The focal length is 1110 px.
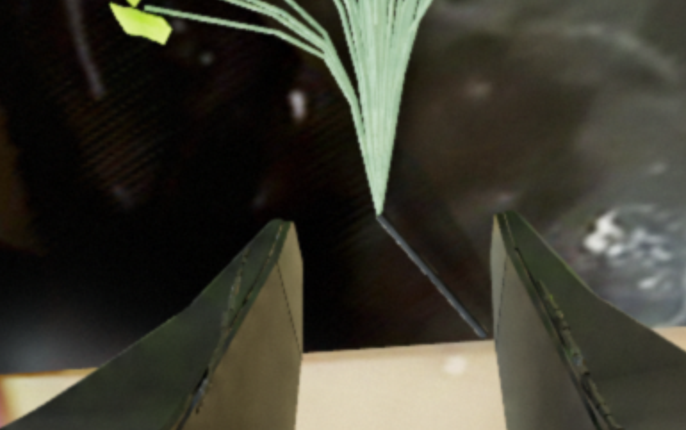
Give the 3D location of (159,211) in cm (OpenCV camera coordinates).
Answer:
(-3.2, -0.1, 19.5)

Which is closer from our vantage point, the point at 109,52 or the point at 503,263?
the point at 503,263

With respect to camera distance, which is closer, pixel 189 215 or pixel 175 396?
pixel 175 396

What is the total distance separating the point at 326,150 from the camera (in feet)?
0.614

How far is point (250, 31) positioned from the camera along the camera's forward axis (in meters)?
0.178

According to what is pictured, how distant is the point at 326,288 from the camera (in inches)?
7.88

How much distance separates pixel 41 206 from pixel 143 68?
0.106 feet

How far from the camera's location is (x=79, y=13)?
178mm

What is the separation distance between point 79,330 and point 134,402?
123mm

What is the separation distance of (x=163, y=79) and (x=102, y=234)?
0.105ft

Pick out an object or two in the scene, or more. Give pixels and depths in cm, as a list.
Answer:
- green sprig (383, 65): 17.7 cm

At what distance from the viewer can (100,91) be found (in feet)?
0.606

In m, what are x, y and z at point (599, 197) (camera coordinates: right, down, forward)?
(0.044, -0.003, 0.188)

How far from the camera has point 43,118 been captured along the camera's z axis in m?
0.187

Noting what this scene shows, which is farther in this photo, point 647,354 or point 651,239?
point 651,239

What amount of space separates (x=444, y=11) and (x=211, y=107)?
0.136 feet

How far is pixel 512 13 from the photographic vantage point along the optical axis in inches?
6.85

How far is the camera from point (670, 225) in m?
0.190
